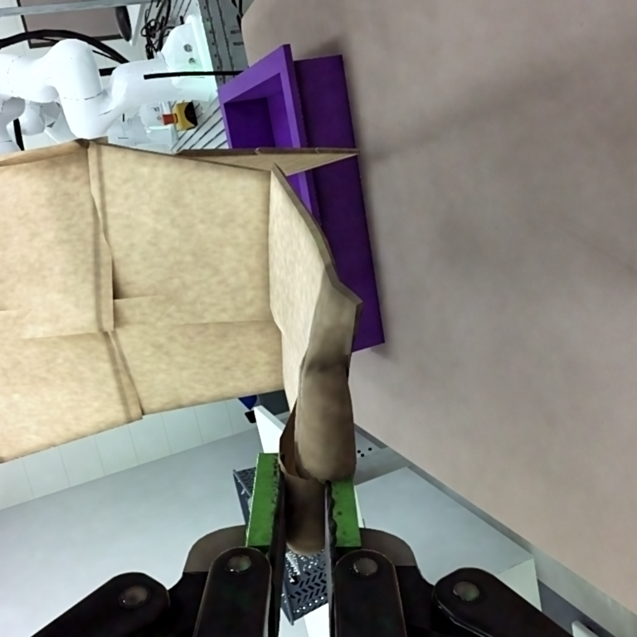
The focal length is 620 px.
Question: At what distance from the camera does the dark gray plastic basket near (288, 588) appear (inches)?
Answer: 43.8 in

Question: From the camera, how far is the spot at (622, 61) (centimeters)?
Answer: 33.7 cm

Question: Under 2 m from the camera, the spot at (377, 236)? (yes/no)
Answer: yes

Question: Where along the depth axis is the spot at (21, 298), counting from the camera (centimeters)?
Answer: 26.4 cm

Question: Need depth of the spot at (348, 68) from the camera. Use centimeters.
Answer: 63.7 cm

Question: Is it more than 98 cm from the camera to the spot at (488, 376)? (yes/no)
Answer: no

